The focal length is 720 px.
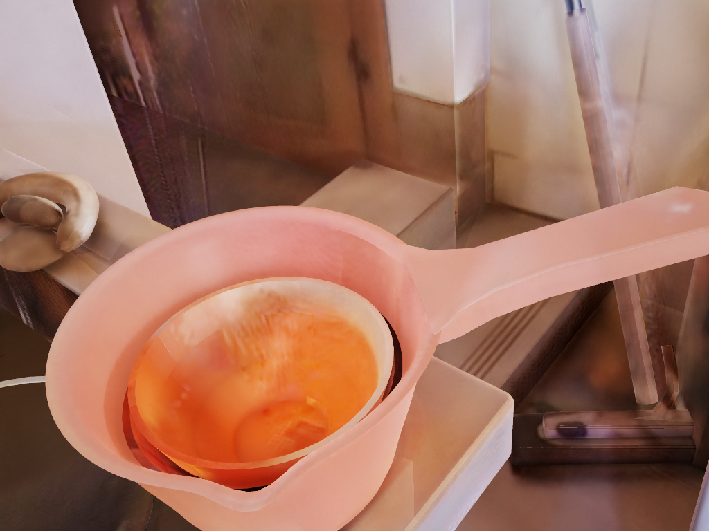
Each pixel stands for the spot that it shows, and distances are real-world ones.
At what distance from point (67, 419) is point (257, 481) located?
0.071 m

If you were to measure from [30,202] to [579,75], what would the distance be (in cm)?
82.0

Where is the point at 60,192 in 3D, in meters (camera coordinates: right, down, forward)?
(-0.209, -0.052, 0.509)

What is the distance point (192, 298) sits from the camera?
0.347m

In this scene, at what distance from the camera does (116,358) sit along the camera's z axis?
31.4 cm

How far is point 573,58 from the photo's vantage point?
3.469ft

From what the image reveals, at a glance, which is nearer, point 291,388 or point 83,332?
point 83,332

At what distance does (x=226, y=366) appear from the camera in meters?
0.342

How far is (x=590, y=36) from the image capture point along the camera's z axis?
1047mm

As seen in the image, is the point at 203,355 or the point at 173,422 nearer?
the point at 173,422

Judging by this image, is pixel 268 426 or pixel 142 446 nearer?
pixel 142 446

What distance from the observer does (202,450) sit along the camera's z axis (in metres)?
0.310

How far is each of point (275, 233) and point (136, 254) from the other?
65 millimetres

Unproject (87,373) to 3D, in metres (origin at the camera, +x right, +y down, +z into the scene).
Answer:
(-0.109, 0.044, 0.291)

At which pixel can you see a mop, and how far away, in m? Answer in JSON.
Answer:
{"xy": [626, 436], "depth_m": 1.162}

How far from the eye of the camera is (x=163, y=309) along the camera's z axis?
0.338 m

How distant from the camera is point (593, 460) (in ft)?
3.852

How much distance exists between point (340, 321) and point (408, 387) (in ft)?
0.304
